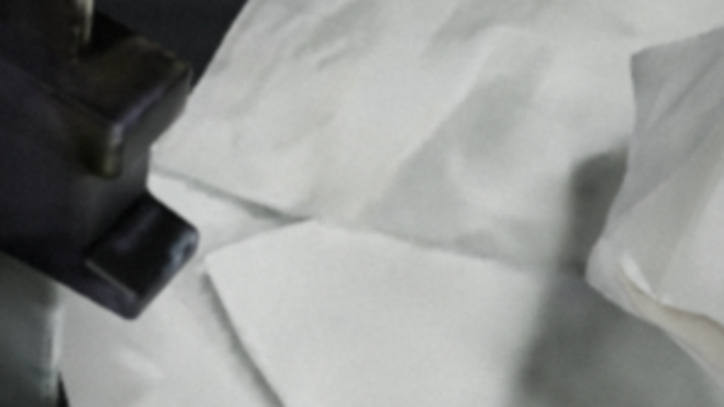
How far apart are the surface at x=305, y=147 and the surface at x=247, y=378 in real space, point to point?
In the real scene, the surface at x=305, y=147 and the surface at x=247, y=378 are separated by 5.7 cm, point to point.
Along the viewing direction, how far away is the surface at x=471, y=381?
The scene depth at the surface at x=471, y=381 is 34.1 cm.
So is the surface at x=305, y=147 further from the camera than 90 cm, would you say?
No
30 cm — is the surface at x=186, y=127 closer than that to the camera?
No
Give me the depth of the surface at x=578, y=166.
The depth of the surface at x=578, y=166 is 38.1 cm.
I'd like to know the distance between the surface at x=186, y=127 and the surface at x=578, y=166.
The segment joining the surface at x=186, y=127 and the surface at x=578, y=166 has a length of 8.3 cm.
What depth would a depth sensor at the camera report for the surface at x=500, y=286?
The image puts the surface at x=500, y=286 at a depth of 35.8 cm.
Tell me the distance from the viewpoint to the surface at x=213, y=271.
The distance between the lens and the surface at x=213, y=271 is 34.2 cm.
